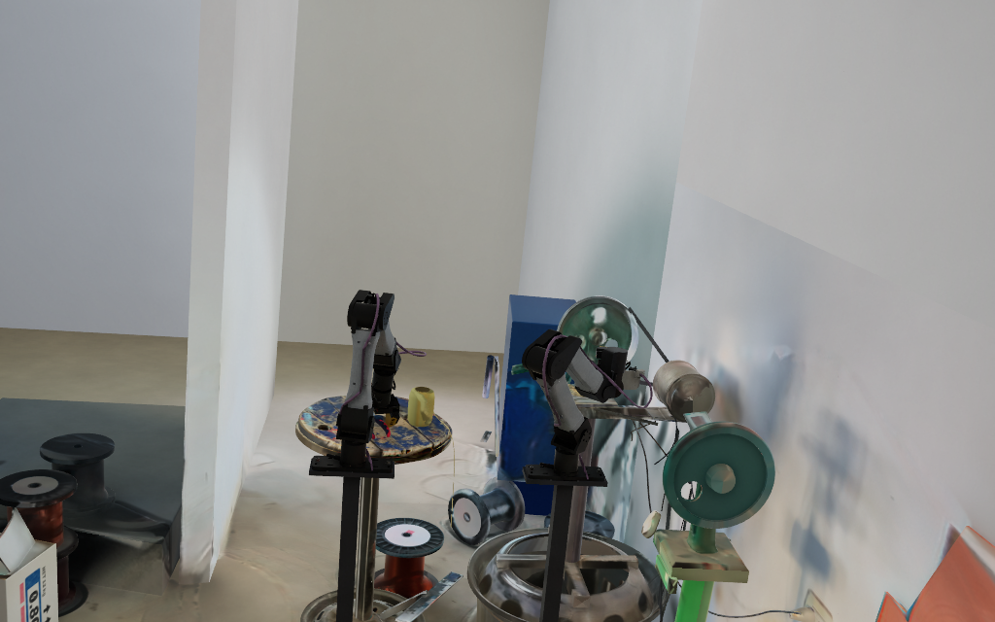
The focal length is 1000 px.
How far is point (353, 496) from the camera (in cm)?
252.0
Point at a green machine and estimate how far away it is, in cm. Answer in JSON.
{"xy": [735, 478], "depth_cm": 207.1}
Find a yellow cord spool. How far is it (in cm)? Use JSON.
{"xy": [423, 418], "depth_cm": 293.9}
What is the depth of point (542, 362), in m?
2.371
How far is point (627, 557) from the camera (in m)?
3.223
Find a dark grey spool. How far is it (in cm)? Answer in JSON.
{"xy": [466, 504], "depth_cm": 392.8}
